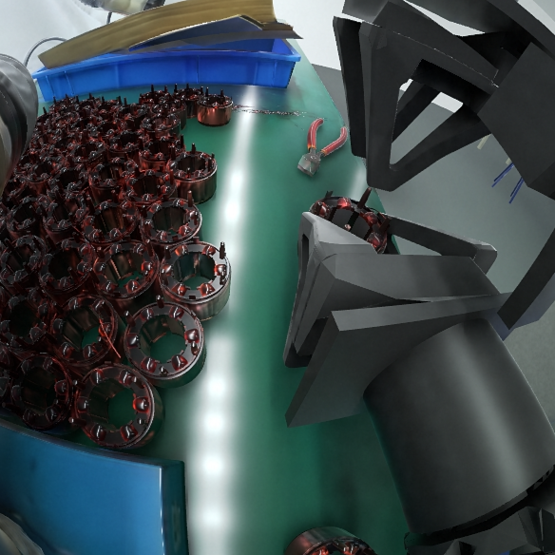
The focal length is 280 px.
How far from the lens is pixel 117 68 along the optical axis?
1.214 feet

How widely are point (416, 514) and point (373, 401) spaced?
41 millimetres

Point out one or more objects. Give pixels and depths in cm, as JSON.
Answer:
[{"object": "stator", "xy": [210, 111], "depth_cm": 32.4}, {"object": "brown cardboard sheets", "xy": [197, 26], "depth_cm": 28.0}]

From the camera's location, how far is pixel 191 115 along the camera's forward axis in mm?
348

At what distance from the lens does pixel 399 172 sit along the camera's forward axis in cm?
11.8

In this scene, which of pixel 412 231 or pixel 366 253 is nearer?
pixel 366 253

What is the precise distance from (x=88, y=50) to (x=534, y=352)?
859mm

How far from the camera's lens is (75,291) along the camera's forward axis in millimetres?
158

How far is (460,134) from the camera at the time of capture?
0.287 ft

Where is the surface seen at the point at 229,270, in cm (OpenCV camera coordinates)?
(-3.1, -0.5, 18.4)

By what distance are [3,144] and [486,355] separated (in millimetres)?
193

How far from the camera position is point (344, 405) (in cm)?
9.7

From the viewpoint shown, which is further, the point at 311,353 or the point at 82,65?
the point at 82,65

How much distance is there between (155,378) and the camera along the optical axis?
13.9cm

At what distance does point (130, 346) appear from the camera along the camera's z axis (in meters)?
0.14

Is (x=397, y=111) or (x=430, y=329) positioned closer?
(x=430, y=329)

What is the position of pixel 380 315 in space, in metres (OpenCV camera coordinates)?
(0.025, 0.009, 0.066)

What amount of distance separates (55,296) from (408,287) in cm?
20.5
